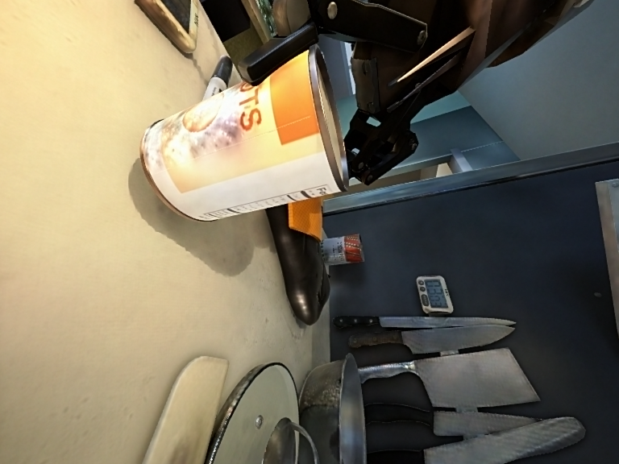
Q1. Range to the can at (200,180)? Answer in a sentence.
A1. The can at (200,180) lies at roughly 108 mm from the camera.

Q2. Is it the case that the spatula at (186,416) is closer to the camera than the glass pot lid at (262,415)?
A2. yes

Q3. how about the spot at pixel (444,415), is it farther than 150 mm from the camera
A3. yes

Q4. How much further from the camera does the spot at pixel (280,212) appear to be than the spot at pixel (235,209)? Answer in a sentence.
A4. The spot at pixel (280,212) is farther from the camera than the spot at pixel (235,209) by 151 mm.

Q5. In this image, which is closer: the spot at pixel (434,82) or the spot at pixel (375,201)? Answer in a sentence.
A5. In the comparison between the spot at pixel (434,82) and the spot at pixel (375,201), the closer to the camera is the spot at pixel (434,82).

